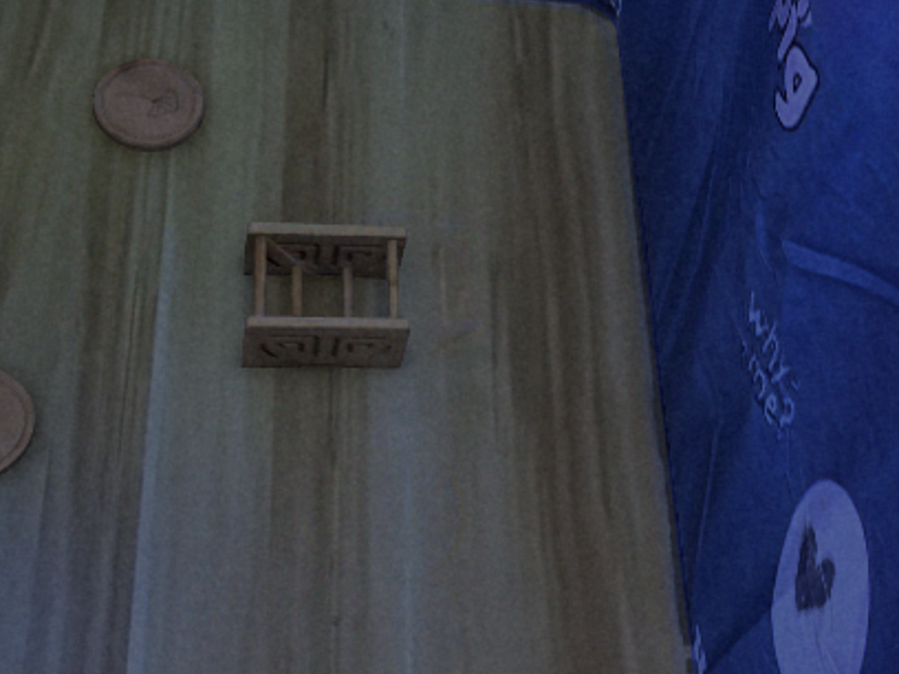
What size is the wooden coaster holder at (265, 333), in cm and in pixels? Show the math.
True size ~ 9.6 cm
Edge pixels: (253, 295), (398, 295)
Size in the image = 398 - 253 = 145 px
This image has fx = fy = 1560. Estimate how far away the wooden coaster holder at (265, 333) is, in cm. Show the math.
Depth = focal length * true size / size in the image = 1560 * 9.6 / 145 = 103.3 cm
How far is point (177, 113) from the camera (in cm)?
115.4
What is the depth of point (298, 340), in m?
1.045
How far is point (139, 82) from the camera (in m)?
1.159
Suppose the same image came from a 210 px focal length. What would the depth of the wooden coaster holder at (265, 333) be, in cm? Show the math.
Depth = focal length * true size / size in the image = 210 * 9.6 / 145 = 13.9 cm
